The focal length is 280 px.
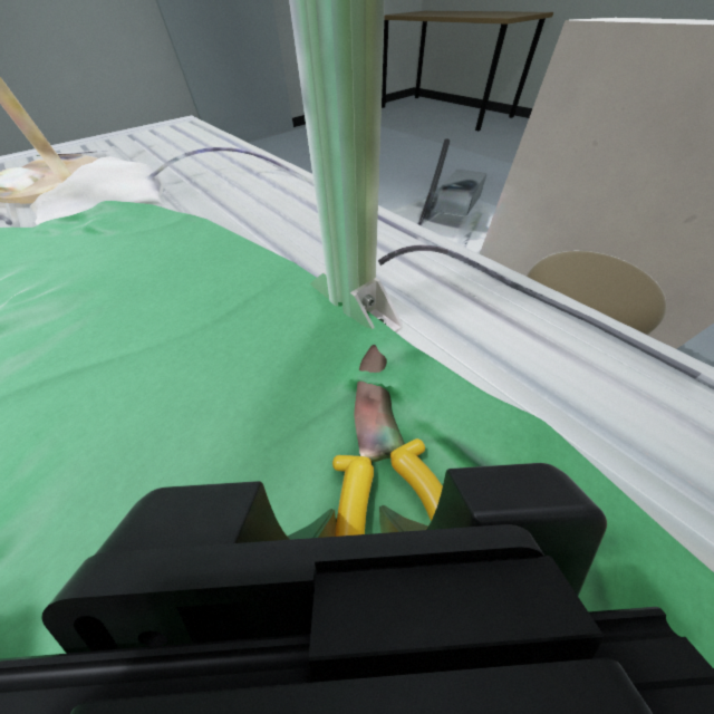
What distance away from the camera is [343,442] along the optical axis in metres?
0.175

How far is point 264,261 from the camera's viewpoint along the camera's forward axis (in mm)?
294

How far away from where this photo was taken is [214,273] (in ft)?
0.935

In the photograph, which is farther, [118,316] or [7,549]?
[118,316]

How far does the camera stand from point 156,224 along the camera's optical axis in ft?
1.143

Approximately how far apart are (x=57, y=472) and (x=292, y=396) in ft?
0.470

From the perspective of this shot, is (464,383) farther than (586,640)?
Yes

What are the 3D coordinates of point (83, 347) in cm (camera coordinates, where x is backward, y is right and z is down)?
(-23.1, -22.4, -0.8)

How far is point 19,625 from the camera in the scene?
0.420 ft

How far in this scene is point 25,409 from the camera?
0.646ft

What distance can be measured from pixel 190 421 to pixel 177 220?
0.292 m

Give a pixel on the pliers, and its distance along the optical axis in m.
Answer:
[351,510], 0.139 m

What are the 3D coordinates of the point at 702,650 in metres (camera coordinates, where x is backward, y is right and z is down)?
(-0.116, 0.142, 0.121)

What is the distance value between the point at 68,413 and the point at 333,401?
7.16 inches

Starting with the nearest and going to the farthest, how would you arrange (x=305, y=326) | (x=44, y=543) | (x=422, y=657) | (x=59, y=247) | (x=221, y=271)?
(x=422, y=657) < (x=44, y=543) < (x=305, y=326) < (x=221, y=271) < (x=59, y=247)

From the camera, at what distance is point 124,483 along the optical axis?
16.5cm

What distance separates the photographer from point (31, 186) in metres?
0.410

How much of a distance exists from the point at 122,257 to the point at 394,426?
0.345 metres
